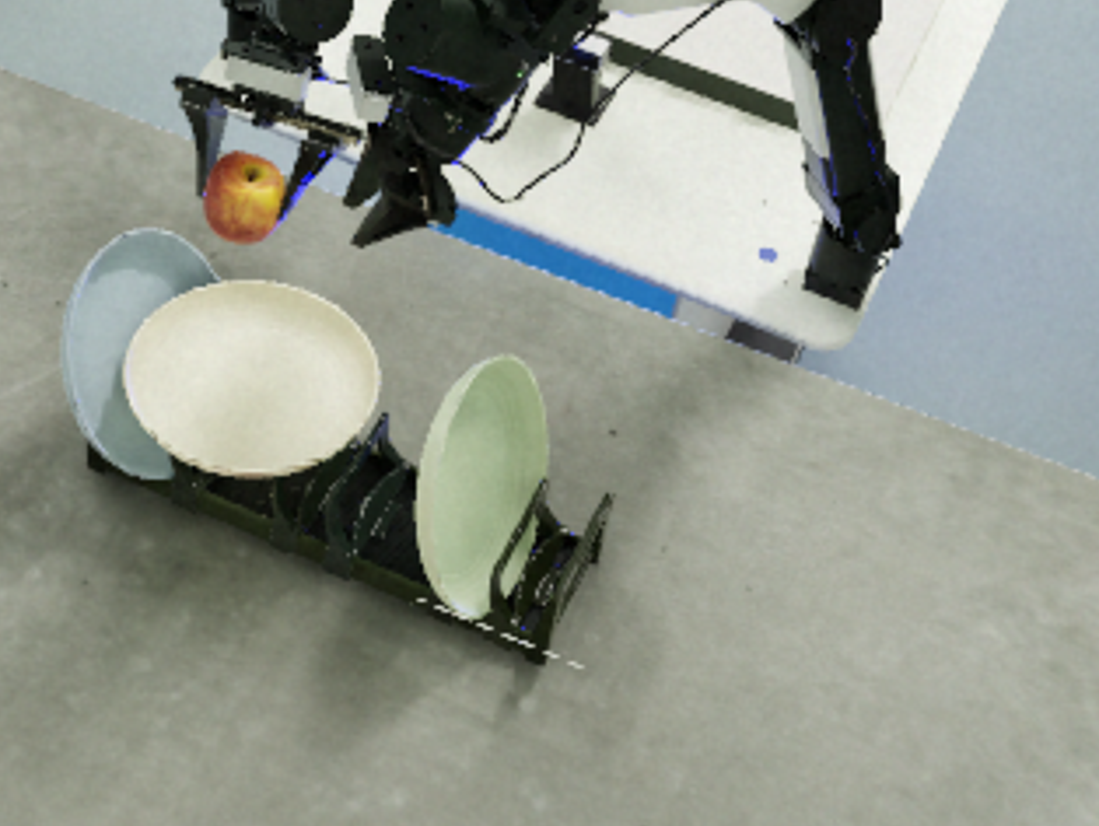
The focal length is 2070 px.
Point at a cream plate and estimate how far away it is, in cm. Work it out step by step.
Position in the image: (292, 376)
Edges: (122, 378), (378, 378)
Size in the image = 378 - 122 = 256 px
Physical size ~ 19.8 cm
Depth = focal length * physical size / size in the image = 2070 * 19.8 / 256 = 160.1 cm
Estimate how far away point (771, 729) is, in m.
1.53
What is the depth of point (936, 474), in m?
1.73
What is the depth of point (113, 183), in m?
1.89
